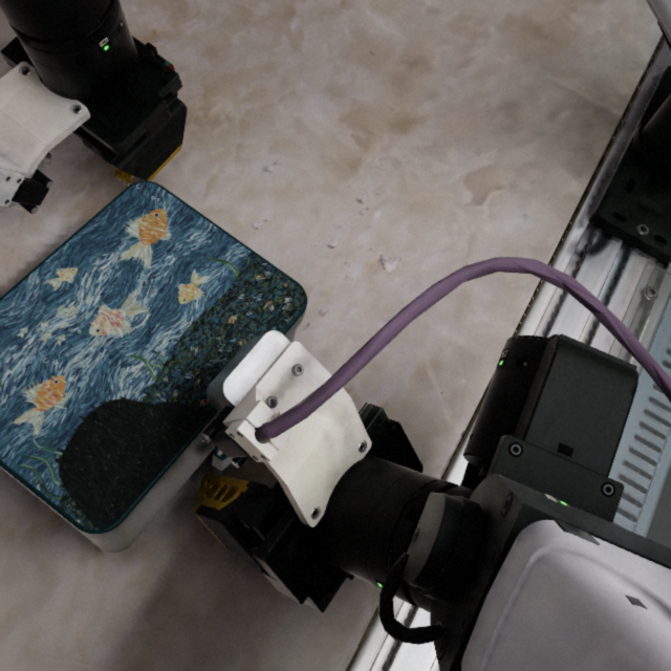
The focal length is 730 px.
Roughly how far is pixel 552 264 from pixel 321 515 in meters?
0.303

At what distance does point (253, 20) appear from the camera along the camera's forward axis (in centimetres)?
60.8

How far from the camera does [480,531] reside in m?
0.237

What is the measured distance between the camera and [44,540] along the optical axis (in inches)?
16.12

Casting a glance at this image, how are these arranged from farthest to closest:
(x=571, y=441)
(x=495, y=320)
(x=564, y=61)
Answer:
(x=564, y=61) → (x=495, y=320) → (x=571, y=441)

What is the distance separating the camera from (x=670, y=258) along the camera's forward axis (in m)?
0.556

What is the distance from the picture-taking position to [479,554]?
0.227 meters

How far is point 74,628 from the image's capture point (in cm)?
39.3

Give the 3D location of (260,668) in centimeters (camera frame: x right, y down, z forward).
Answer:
(-4.1, 18.1, 39.9)

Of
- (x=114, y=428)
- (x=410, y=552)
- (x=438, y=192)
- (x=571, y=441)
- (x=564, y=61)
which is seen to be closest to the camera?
(x=410, y=552)

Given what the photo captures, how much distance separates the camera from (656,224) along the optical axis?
0.563 meters

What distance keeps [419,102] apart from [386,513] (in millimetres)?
387

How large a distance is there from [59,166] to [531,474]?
0.397 meters

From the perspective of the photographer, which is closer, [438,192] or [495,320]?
[495,320]

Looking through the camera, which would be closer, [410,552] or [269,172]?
[410,552]

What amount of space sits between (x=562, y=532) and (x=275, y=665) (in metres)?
0.260

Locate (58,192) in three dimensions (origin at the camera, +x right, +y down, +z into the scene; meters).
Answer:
(-0.192, -0.099, 0.507)

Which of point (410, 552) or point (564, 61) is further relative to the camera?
point (564, 61)

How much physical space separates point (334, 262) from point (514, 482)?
0.989ft

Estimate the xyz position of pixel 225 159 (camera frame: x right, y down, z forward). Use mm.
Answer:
(-81, -130, 542)

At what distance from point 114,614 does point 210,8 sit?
1.543 ft

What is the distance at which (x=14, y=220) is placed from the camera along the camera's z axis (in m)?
0.492

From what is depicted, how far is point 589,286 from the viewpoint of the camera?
21.50 inches
